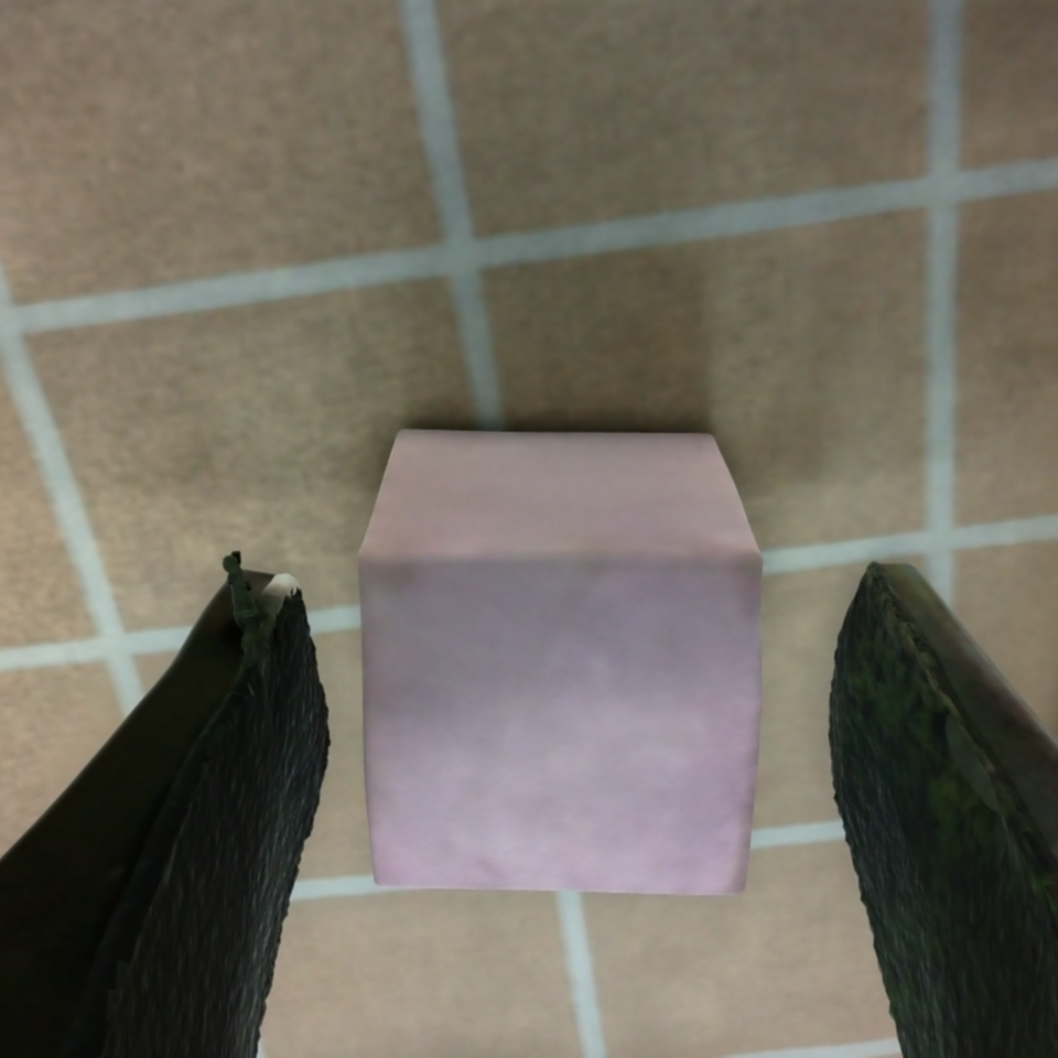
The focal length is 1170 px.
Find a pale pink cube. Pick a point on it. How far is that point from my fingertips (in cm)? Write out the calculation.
Where the fingertips would meet: pixel (575, 632), depth ~ 11.0 cm
Pale pink cube: pixel (546, 593), depth ~ 9.5 cm
Forward = object depth - fingertip depth = 9.5 - 11.0 = -1.5 cm
Right of the fingertips ~ -0.3 cm
Down from the fingertips ~ -0.4 cm
Straight-line distance = sqrt(forward**2 + right**2 + down**2) = sqrt((-1.5)**2 + (-0.3)**2 + (-0.4)**2) = 1.6 cm
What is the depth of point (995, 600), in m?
0.14
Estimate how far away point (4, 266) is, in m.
0.12
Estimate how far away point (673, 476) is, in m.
0.11
